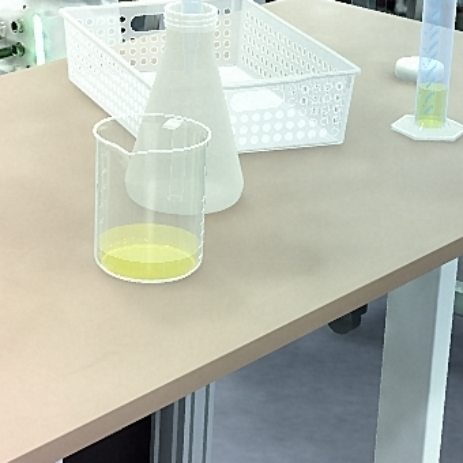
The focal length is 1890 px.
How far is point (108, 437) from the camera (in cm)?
242.3
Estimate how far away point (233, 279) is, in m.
1.49
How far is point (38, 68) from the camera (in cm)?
199.4
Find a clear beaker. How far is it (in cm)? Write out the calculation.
Position in the image: (135, 240)
Opposite edges: (151, 113), (151, 283)
Apparent size = 283 - 113 = 170 px
Actual size ≈ 14.1 cm
Depth = focal length * actual size / apparent size = 1890 * 14.1 / 170 = 156.8 cm
